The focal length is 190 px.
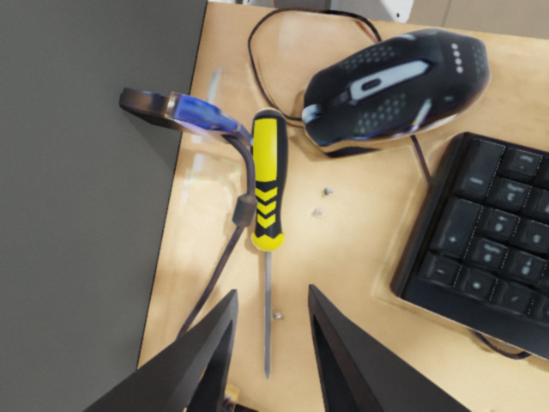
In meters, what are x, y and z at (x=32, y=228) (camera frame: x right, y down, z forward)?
(-0.116, 0.011, 0.089)

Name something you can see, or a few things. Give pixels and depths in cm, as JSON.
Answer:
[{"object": "black mouse cord", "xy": [349, 14], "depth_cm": 14.6}, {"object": "black cable", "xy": [247, 211], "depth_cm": 12.1}]

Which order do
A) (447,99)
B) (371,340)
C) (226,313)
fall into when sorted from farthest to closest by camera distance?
(447,99)
(226,313)
(371,340)

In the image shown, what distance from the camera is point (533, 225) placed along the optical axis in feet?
0.354

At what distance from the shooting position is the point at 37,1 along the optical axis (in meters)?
0.077

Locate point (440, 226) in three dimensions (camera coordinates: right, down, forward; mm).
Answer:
(106, 13, 119)

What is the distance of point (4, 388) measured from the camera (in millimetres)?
92

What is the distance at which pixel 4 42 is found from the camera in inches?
2.82

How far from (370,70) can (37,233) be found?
7.91 inches

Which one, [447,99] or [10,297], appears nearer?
[10,297]

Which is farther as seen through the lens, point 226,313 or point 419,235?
point 419,235

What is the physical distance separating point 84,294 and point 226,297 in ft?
0.327

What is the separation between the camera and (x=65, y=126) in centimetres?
9.3

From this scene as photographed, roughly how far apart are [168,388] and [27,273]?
10.6cm

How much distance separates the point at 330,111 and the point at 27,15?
0.487 feet

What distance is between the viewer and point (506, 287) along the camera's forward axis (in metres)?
0.108

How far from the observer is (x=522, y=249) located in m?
0.113

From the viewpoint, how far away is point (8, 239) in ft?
0.272
